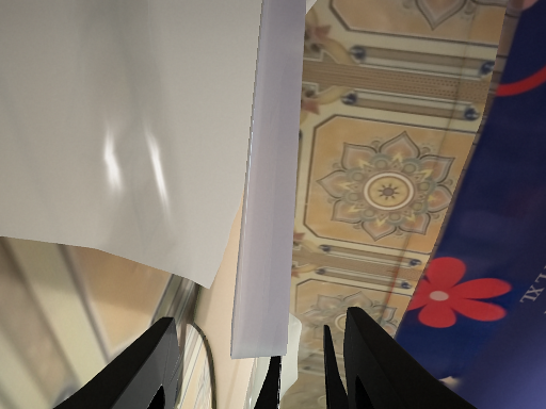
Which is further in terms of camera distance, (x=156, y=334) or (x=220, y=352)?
(x=220, y=352)

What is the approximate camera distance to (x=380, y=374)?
0.072m

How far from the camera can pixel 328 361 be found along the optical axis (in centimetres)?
30.0

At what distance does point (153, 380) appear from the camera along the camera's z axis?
0.083m

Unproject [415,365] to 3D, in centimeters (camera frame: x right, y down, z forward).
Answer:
(2.3, 2.6, 7.1)

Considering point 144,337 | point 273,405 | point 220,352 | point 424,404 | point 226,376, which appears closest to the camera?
point 424,404

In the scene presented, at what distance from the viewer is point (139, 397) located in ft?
0.250

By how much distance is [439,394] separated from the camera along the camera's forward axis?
0.063 metres

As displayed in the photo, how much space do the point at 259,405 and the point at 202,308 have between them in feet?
0.247

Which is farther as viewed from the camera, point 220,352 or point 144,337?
point 220,352

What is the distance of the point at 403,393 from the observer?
0.063 meters

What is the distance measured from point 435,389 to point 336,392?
24.6 centimetres

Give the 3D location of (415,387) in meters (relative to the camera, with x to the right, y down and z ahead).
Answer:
(0.021, 0.027, 0.065)

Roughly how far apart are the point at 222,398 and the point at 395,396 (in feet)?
1.465

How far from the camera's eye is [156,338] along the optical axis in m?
0.088

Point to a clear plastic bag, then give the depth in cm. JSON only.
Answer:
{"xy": [254, 279], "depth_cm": 9.4}

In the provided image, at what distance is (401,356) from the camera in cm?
7.4
